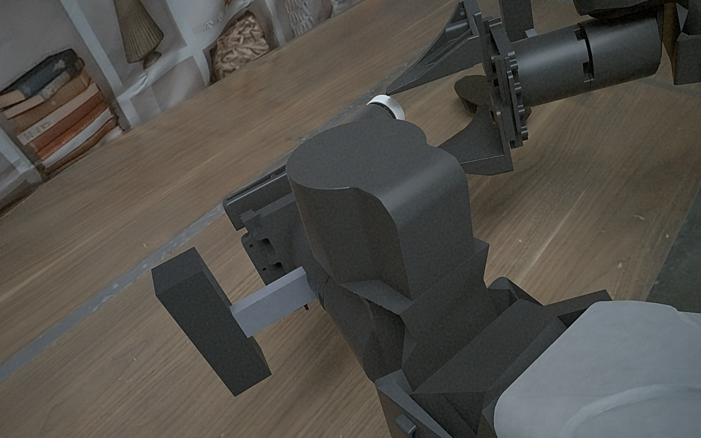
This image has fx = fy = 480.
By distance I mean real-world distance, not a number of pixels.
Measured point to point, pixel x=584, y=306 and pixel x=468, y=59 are 10 inches apart.
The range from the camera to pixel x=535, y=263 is 21 inches.
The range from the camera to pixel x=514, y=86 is 15 inches.
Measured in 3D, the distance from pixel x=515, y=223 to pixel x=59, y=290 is 21 inches.
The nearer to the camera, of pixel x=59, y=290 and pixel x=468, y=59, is pixel x=468, y=59.
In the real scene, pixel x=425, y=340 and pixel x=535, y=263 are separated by 15 inches, point to point.
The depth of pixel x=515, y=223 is 23 inches.
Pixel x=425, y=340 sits 7 inches from the camera.
